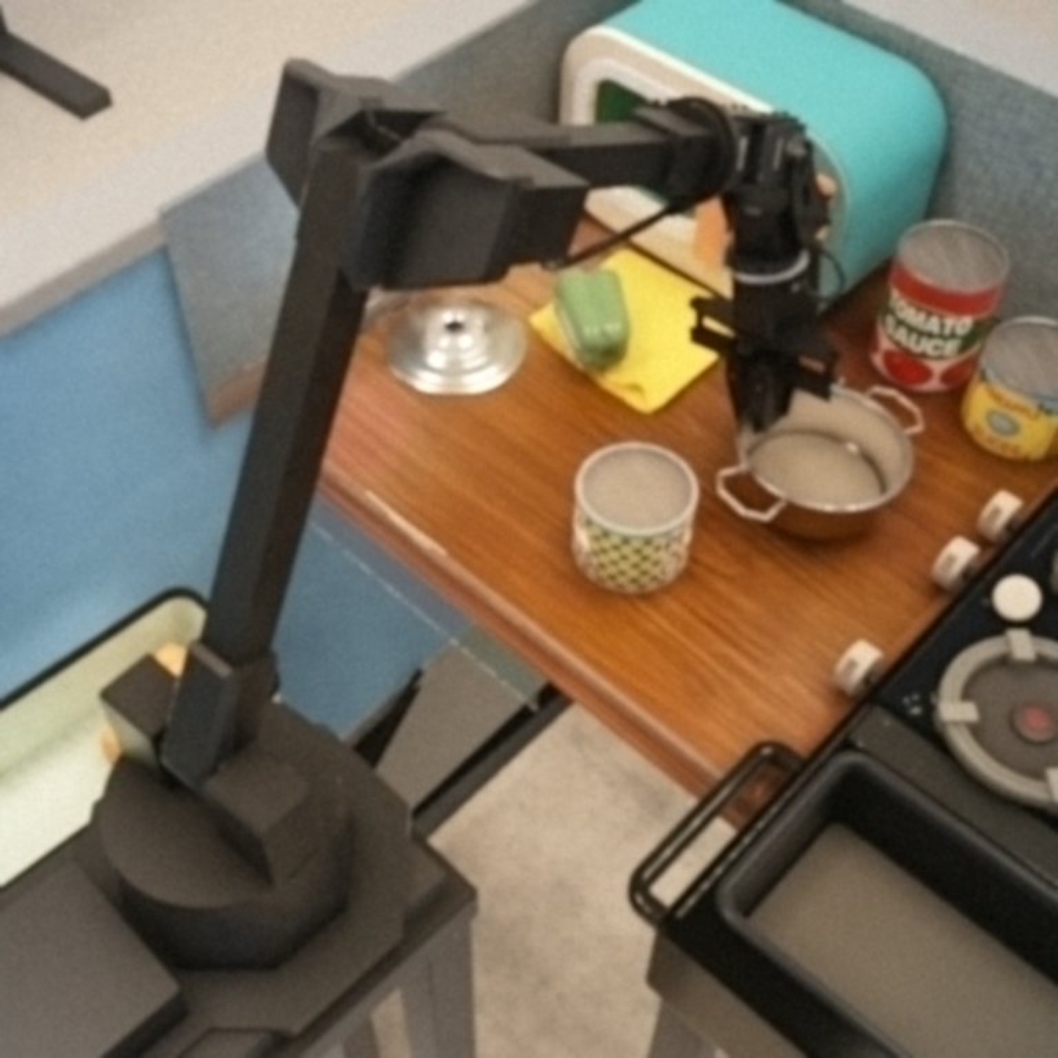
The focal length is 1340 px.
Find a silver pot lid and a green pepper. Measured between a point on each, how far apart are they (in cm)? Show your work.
Silver pot lid: pixel (456, 339), depth: about 84.2 cm
Green pepper: pixel (597, 331), depth: about 81.5 cm
Offset in the image plane: about 8.7 cm
Depth offset = 84.2 - 81.5 = 2.7 cm
Straight-line distance = sqrt(offset in the image plane^2 + depth offset^2) = sqrt(8.7^2 + 2.7^2) = 9.1 cm
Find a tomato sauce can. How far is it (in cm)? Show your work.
Location: (909, 347)
Edges: (909, 389), (963, 226)
Size in pixels = sqrt((963 - 909)^2 + (389 - 226)^2) = 172 px
Real size: about 10.4 cm
Depth = focal length * real size / size in pixels = 1340 * 10.4 / 172 = 81.0 cm
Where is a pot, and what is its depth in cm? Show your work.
Location: (814, 486)
Edges: (737, 424), (905, 483)
Size in pixels = sqrt((905 - 737)^2 + (483 - 424)^2) = 178 px
Real size: about 9.8 cm
Depth = focal length * real size / size in pixels = 1340 * 9.8 / 178 = 73.8 cm
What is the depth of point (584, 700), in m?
0.719
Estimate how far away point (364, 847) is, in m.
0.634
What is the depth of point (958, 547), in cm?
72.4
